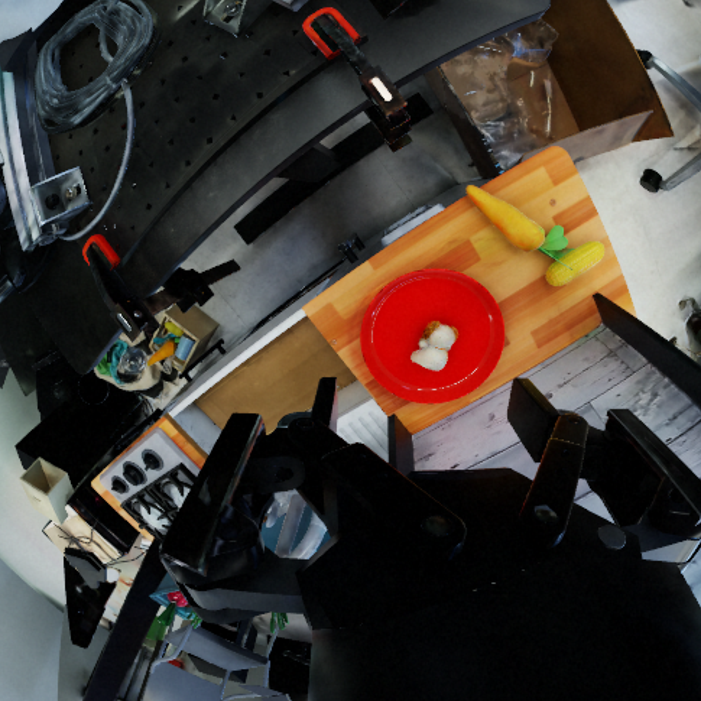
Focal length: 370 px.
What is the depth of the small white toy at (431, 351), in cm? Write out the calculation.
Real size ≈ 5.5 cm
Edge pixels: (425, 366), (443, 325)
Size in pixels = sqrt((443 - 425)^2 + (366 - 325)^2) = 45 px
Depth = focal length * real size / size in pixels = 370 * 5.5 / 45 = 45.2 cm
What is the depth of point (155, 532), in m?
0.661
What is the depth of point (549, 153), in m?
0.363
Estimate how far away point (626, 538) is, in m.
0.069
